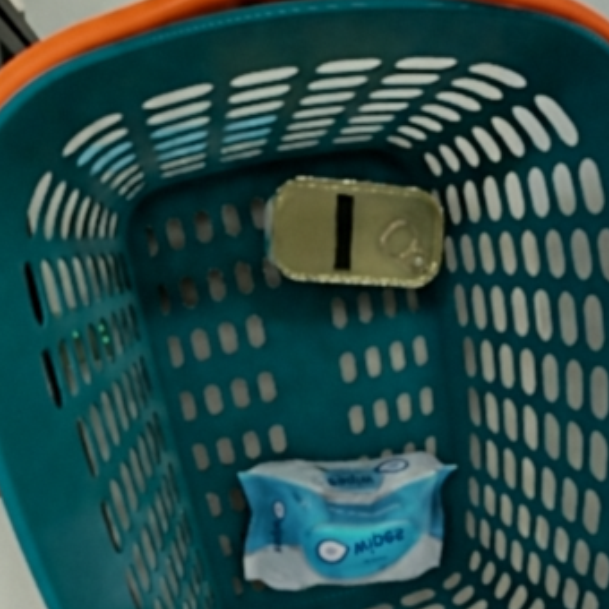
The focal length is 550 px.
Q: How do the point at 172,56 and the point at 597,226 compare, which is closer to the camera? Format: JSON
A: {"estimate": "point at 172,56"}
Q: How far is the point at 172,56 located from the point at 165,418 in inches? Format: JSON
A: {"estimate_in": 9}
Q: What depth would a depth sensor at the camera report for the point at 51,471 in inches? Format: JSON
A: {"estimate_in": 6}
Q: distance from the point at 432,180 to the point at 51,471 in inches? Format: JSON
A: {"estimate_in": 11}
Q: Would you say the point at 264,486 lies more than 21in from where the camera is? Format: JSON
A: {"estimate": false}
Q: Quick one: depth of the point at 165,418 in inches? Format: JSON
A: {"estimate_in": 13}
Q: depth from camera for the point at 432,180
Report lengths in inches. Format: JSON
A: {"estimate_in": 13}
